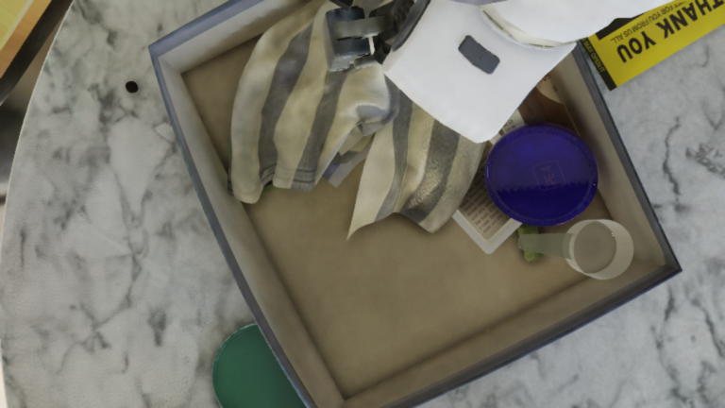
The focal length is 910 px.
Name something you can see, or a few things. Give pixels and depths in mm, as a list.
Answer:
- translucent scoop (596,256): 736 mm

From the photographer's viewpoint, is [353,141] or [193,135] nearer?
[193,135]

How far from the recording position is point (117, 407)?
2.448ft

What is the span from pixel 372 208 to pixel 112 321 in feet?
0.779

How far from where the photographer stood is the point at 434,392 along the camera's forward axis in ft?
2.060

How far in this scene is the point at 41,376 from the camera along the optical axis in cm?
74.7

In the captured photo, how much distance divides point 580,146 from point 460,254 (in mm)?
133

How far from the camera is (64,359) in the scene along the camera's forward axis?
0.747 metres

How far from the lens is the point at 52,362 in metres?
0.747

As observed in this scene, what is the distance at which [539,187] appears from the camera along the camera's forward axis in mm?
701

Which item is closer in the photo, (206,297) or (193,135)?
(193,135)

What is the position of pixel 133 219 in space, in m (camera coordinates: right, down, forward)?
(-0.189, 0.013, 0.746)

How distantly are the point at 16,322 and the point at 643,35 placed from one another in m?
0.565

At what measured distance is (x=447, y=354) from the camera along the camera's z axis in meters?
0.722

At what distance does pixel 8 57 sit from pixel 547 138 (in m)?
0.473

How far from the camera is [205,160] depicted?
68.5 cm

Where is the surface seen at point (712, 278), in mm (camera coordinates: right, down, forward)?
(285, 60, 738)
